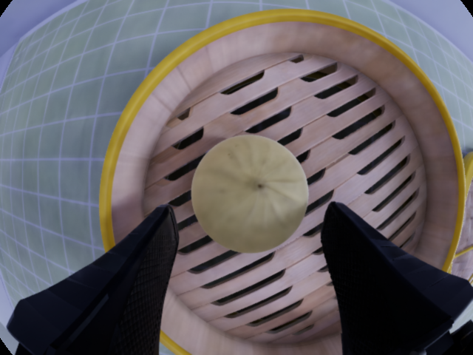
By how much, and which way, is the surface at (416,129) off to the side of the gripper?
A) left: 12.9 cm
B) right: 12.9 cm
B) right: 12.9 cm
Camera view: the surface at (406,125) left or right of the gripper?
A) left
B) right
B) right
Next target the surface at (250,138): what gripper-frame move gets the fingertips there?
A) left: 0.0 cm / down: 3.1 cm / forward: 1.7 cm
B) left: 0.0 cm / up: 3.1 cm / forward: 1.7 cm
B) left: 0.0 cm / up: 3.1 cm / forward: 1.7 cm
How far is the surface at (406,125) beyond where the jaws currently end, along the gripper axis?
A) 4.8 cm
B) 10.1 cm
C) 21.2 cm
A) 4.8 cm
